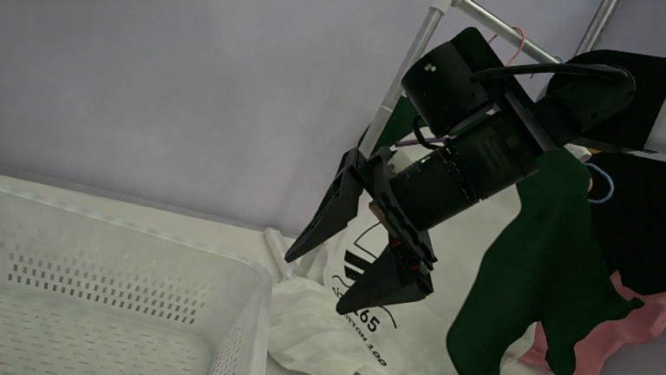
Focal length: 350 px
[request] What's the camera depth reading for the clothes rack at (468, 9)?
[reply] 53 cm, roughly.
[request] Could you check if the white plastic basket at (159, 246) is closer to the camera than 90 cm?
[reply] yes
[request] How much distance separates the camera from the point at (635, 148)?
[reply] Maybe 22 cm.
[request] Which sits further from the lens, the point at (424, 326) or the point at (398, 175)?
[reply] The more distant is the point at (424, 326).
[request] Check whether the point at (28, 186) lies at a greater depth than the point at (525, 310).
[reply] yes
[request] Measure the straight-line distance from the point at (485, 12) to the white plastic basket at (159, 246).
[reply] That's roughly 57 cm.
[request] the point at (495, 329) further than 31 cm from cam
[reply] yes
